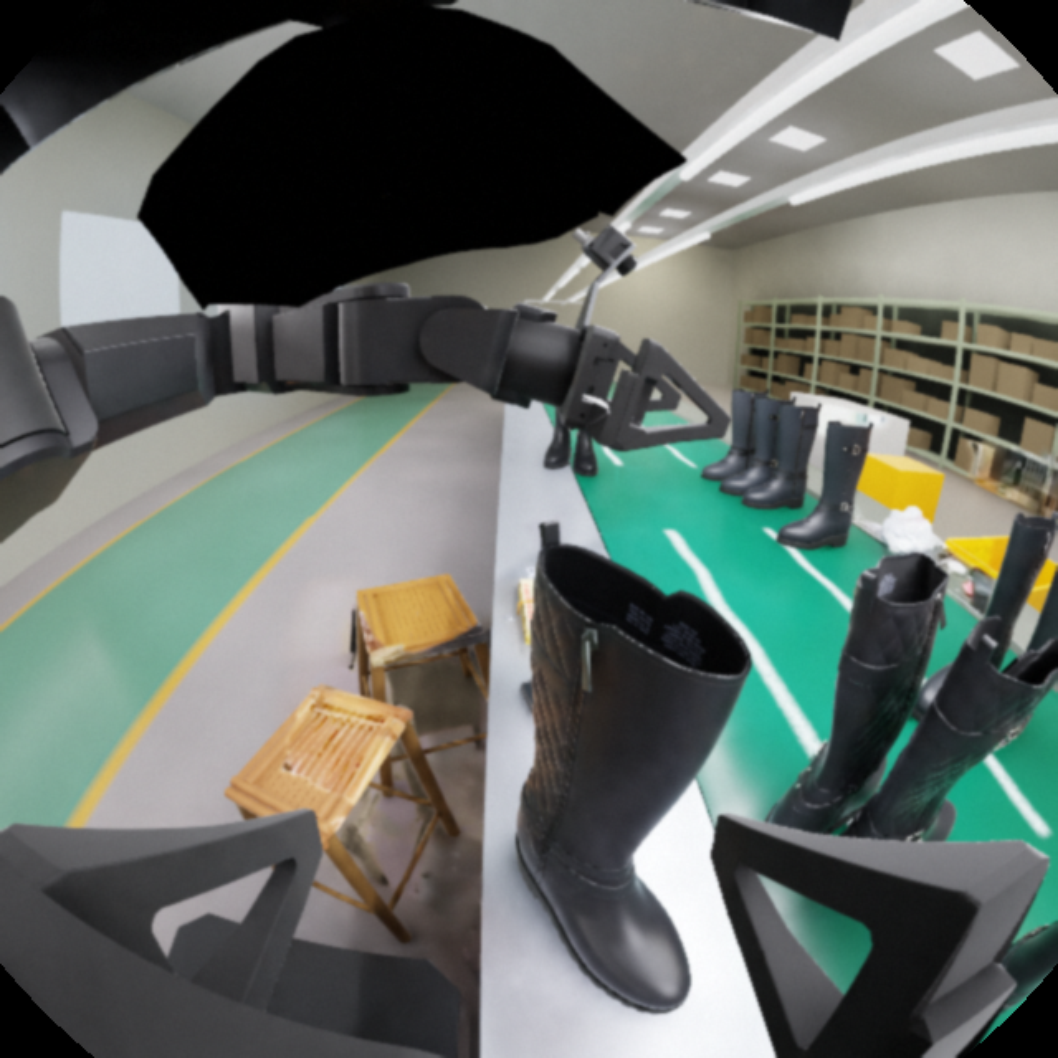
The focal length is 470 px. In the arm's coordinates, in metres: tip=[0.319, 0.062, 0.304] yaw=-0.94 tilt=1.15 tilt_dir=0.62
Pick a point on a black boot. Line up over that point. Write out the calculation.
Black boot: at (599, 635)
Going straight down, the gripper lands at: (522, 1018)
Gap right in the picture ≈ 0.037 m
Gap up in the picture ≈ 0.124 m
Picture right, in the arm's axes = (cos(yaw), sin(yaw)) = (cos(-0.94), sin(-0.94)) = (0.590, -0.808)
Picture up, in the arm's axes = (-sin(yaw), cos(yaw)) = (0.808, 0.590)
Move = gap right × picture right + gap up × picture up = 0.037 × (0.590, -0.808) + 0.124 × (0.808, 0.590) = (0.122, 0.043) m
New position = tip + move = (0.319, 0.062) + (0.122, 0.043) = (0.441, 0.105) m
Distance to move = √(0.122² + 0.043²) = 0.129 m
Already lined up (within 0.02 m)? 0.129 ≥ 0.02, so no
